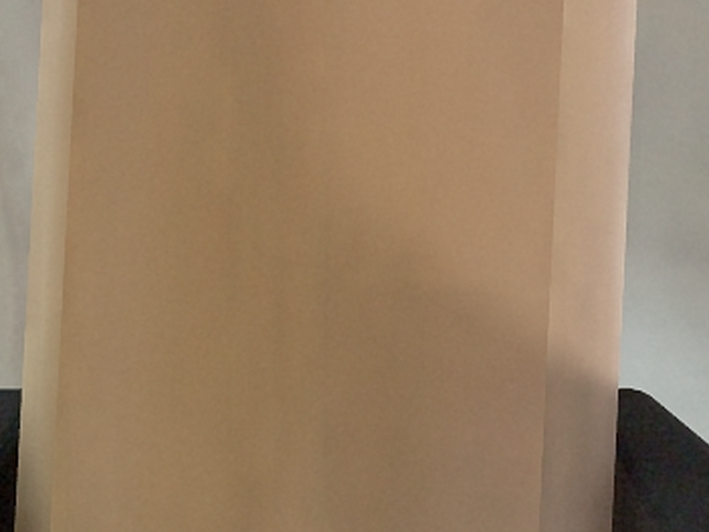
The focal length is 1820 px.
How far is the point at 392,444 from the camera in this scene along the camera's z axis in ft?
0.242

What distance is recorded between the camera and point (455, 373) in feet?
0.246

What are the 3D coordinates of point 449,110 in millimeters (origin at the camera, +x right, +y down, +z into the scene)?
(4, -6, 76)

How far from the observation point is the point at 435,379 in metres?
0.075

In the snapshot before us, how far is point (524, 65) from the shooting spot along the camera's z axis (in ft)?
0.253

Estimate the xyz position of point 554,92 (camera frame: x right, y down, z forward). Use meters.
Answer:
(0.009, -0.007, 0.078)

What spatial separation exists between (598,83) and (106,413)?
2.6 cm

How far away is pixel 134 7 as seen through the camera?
0.078 m

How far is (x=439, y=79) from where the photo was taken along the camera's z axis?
0.249 feet

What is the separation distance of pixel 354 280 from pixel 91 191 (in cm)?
1.3

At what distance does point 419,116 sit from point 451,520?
0.017 meters

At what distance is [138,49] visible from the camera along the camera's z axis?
0.078 m

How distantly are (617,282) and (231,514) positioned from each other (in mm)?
22

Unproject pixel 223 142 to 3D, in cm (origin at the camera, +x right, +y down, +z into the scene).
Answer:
(-0.5, -0.5, 7.5)

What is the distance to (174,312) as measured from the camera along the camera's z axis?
2.97 inches

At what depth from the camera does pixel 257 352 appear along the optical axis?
0.242ft
